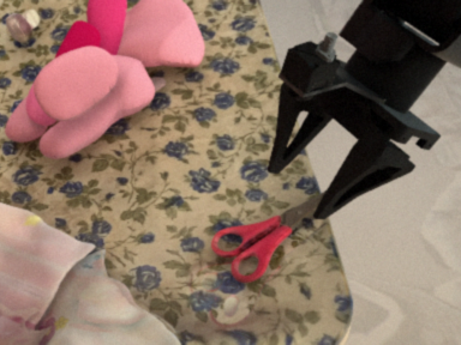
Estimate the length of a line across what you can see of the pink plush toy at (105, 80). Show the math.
Physical size ≈ 10.7 cm
Opposite edges: (67, 32), (131, 114)
Apparent size = √((131 - 67)² + (114 - 32)²) = 104 px
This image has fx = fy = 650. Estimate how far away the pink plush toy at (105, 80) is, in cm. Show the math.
Distance from the camera = focal length × physical size / apparent size = 650 × 10.7 / 104 = 66.9 cm
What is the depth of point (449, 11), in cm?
41.9
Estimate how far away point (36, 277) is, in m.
0.52
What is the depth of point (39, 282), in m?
0.52
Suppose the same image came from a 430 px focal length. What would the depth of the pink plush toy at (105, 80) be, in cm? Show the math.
Distance from the camera = focal length × physical size / apparent size = 430 × 10.7 / 104 = 44.2 cm
